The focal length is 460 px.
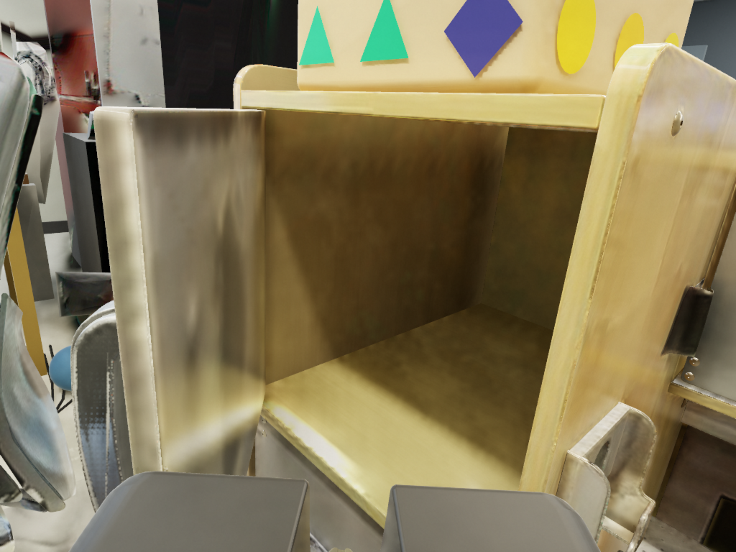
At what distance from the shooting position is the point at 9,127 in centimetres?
47.1

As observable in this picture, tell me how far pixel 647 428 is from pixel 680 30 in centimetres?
23.9

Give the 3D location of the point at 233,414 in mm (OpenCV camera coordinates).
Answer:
(-76, 78, 260)

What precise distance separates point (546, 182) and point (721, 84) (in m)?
0.35

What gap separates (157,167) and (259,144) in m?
0.20

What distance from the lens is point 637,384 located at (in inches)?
11.23

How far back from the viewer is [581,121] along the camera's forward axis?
0.17 m

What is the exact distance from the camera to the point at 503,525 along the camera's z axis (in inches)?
1.76

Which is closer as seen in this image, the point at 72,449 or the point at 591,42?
the point at 591,42

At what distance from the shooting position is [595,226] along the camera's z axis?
17.3 cm

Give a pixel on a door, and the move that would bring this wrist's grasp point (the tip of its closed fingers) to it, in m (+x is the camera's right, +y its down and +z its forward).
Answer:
[163, 373], offset (-0.053, -0.059, -0.004)

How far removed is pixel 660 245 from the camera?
0.747 feet

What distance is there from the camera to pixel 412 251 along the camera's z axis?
52.9 cm

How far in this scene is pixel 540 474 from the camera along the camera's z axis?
210 mm

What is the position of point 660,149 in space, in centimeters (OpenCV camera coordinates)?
(11.8, -5.1, 18.6)

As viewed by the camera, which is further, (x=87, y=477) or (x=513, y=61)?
(x=513, y=61)

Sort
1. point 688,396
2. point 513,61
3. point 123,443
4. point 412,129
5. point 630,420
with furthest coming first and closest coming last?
point 412,129 → point 688,396 → point 630,420 → point 513,61 → point 123,443

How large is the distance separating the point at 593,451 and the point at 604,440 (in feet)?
0.05
